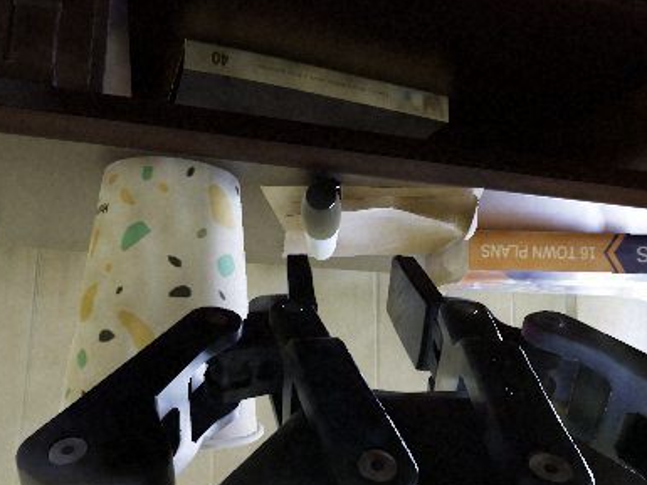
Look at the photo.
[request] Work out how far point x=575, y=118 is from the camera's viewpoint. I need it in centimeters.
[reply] 43.9
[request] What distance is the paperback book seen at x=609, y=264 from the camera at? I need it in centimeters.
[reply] 32.2
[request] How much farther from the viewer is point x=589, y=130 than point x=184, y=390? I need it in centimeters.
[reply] 33.2
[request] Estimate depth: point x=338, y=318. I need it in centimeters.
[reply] 51.6
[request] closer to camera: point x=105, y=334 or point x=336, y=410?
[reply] point x=336, y=410
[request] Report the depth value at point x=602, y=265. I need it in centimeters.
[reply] 32.2
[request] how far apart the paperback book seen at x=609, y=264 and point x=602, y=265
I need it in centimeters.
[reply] 0.4
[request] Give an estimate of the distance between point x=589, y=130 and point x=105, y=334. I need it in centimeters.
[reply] 40.6
